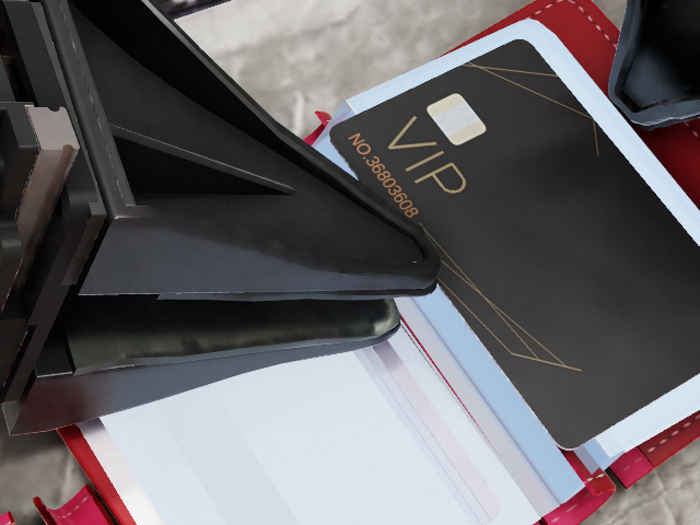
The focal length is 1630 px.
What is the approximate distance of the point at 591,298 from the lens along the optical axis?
13.07 inches

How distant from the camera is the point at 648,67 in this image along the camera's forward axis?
13.91 inches

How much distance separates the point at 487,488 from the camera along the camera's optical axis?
328 millimetres

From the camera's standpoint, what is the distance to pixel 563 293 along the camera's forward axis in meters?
0.332

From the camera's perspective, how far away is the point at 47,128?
260 mm

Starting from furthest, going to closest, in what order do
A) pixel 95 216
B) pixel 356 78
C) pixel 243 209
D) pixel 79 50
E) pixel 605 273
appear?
1. pixel 356 78
2. pixel 605 273
3. pixel 243 209
4. pixel 79 50
5. pixel 95 216

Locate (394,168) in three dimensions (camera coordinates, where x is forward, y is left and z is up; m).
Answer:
(0.341, -0.009, 0.020)

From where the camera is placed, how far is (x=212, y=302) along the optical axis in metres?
0.322

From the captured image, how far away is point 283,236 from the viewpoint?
31.1 cm

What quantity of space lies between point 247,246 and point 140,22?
57 millimetres

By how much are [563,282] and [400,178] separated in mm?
40

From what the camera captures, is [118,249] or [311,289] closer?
[118,249]

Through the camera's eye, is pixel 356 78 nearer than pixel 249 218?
No

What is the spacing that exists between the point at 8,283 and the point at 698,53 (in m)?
0.154

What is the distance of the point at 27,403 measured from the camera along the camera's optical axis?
306 millimetres

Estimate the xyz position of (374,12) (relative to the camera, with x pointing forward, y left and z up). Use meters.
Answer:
(0.382, -0.006, 0.059)

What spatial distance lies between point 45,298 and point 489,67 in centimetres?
12.3

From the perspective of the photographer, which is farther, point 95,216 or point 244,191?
point 244,191

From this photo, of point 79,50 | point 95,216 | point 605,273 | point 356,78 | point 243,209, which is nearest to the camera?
point 95,216

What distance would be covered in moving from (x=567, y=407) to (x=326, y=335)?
0.050 meters

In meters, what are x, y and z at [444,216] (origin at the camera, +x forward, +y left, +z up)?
(0.337, -0.020, 0.010)

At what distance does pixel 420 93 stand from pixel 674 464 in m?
0.095

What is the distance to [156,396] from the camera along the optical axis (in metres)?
0.321
